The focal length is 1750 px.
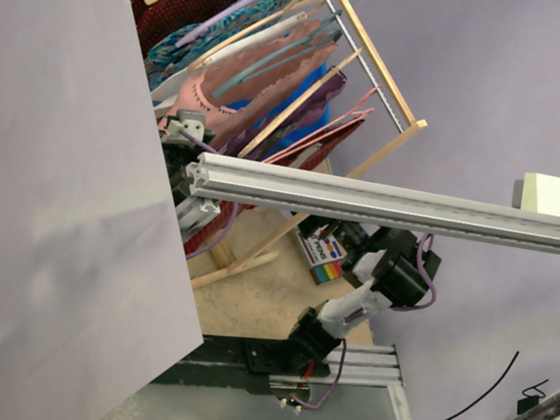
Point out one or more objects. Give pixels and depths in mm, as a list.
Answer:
- teal hanger (328, 20): 3151 mm
- lavender hanger (199, 30): 3097 mm
- beige hanger (292, 4): 3167 mm
- wooden clothes rack (362, 168): 3133 mm
- pink hanger (370, 110): 3333 mm

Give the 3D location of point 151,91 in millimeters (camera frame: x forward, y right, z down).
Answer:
(3263, -240, -221)

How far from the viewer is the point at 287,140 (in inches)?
139.39

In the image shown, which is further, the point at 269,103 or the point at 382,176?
the point at 382,176

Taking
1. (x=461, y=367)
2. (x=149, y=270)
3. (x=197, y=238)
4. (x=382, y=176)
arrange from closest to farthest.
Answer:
1. (x=149, y=270)
2. (x=197, y=238)
3. (x=461, y=367)
4. (x=382, y=176)

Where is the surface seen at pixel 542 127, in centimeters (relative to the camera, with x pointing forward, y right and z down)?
(335.0, 50.2, -15.7)

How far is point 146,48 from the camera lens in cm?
335.7

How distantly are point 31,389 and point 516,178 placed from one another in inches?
52.07

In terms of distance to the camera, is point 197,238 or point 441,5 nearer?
point 197,238

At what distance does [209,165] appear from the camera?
211.4 centimetres

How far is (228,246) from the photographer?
3.433 m

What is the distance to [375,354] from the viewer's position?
11.756 ft

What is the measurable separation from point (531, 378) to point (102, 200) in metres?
1.289

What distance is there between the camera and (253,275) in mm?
3491

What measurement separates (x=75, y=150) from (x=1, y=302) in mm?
269

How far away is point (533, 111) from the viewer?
11.065 ft

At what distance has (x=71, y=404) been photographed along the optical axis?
2.297 meters

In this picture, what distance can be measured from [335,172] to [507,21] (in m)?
0.565
